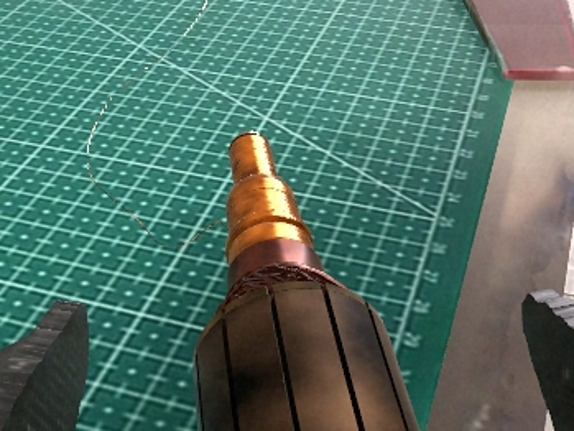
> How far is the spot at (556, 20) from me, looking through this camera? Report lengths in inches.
11.2 in.
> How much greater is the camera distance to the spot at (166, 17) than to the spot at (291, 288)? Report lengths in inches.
6.1 in.
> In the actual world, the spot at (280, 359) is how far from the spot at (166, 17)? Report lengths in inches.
7.5 in.
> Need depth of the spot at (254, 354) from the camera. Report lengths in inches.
5.2 in.
